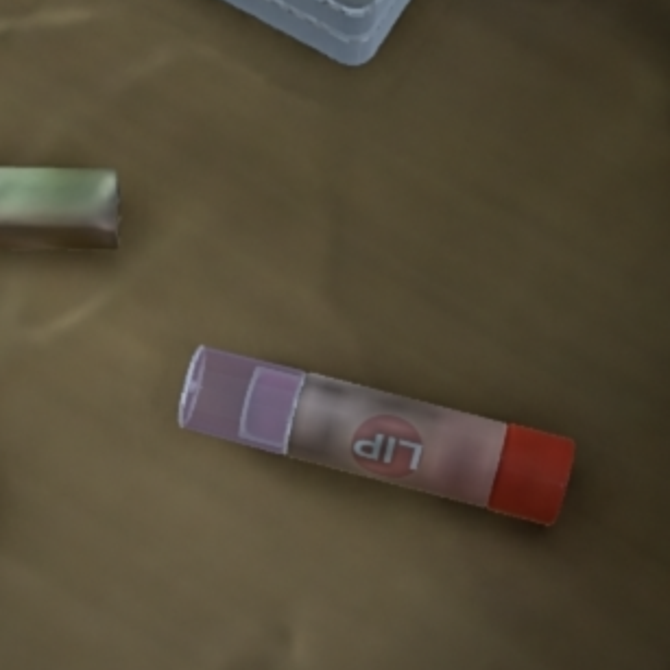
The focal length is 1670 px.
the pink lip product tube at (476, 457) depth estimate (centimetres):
30.4
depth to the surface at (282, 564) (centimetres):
31.2
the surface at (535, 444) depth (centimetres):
30.5
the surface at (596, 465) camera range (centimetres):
32.2
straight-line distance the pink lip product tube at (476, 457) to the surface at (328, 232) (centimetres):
6.1
